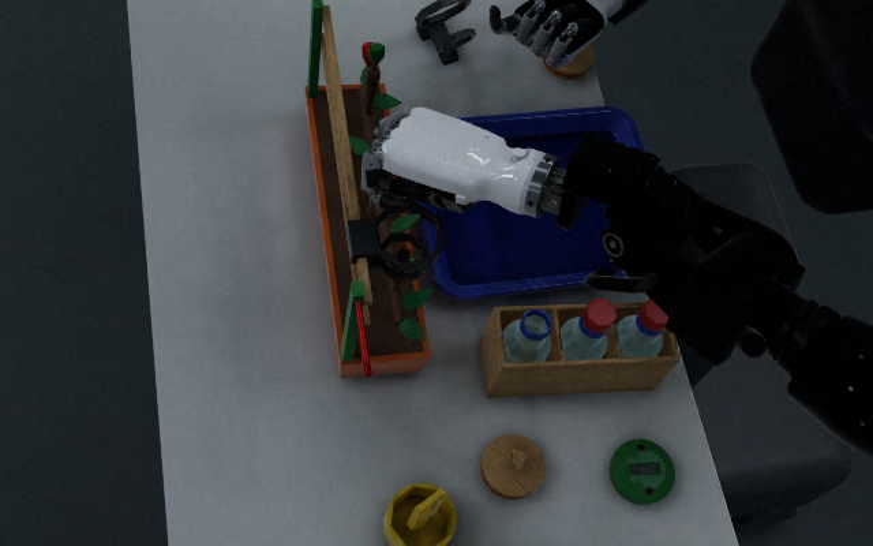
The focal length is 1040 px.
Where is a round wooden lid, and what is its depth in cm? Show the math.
Location: (508, 460)
Opposite edges: (497, 496), (527, 438)
Size in pixels = √((527 − 497)² + (496 − 438)²) = 65 px
Physical size ≈ 6.5 cm
Depth = focal length × physical size / size in pixels = 1040 × 6.5 / 65 = 104.0 cm
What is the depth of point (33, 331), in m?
1.793
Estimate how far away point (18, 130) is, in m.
1.968
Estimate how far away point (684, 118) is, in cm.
221.0
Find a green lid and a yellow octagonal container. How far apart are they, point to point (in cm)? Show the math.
Green lid: at (639, 483), depth ≈ 103.6 cm
Yellow octagonal container: at (413, 515), depth ≈ 93.3 cm
Gap across the image ≈ 22.1 cm
Depth gap = 103.6 − 93.3 = 10.3 cm
Distance = √(gap across the image² + depth gap²) = √(22.1² + 10.3²) = 24.4 cm
